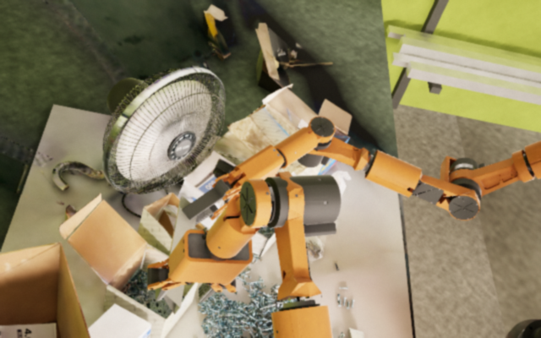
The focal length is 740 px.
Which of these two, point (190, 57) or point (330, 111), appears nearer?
point (330, 111)

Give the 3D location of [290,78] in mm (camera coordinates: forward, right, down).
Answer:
(2089, 56, -255)

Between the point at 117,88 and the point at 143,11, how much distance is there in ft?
2.19

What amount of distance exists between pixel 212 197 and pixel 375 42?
4.147 feet

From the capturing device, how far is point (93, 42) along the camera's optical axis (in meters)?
1.99

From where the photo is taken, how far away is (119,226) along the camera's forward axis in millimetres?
1441

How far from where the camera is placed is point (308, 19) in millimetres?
2310

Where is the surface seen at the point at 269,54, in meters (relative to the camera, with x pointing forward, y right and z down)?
(2.011, -0.003, -0.310)

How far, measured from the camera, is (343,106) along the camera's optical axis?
2.06 metres

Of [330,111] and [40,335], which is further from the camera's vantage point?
[330,111]

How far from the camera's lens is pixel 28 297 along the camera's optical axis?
1.31 m

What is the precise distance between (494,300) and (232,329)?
1611 mm

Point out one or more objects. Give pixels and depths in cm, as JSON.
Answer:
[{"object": "desk fan", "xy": [172, 122], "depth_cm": 149.7}]

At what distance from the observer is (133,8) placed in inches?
84.14

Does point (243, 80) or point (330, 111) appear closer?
point (330, 111)

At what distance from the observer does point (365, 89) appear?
84.00 inches

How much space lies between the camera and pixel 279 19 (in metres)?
2.28

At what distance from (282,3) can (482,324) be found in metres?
1.35
